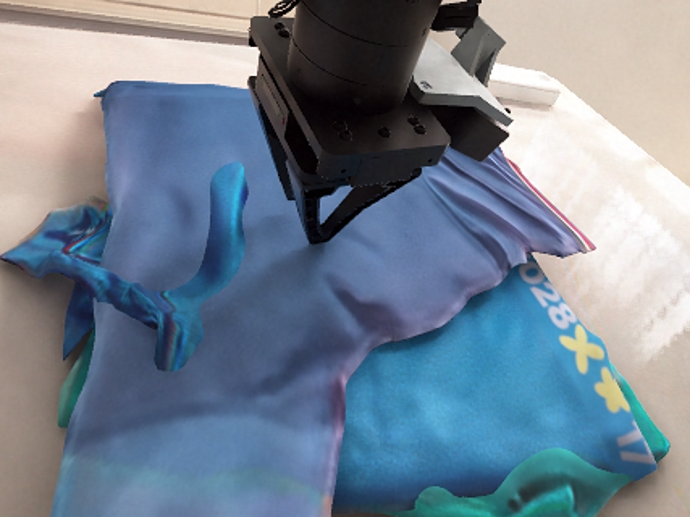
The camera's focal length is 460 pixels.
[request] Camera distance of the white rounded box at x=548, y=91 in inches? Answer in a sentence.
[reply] From where the picture was taken, the white rounded box at x=548, y=91 is about 24.4 inches away.
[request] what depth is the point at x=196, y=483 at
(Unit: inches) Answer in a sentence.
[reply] Along the camera's viewing axis, the point at x=196, y=483 is 6.9 inches out.
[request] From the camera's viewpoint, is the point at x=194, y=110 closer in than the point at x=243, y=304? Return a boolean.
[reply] false
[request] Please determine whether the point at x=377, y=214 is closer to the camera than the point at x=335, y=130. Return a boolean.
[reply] false
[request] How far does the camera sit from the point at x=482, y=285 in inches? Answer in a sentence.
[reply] The point at x=482, y=285 appears at a camera distance of 11.5 inches.
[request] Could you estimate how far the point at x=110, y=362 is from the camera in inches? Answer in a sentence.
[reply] The point at x=110, y=362 sits 8.3 inches from the camera.
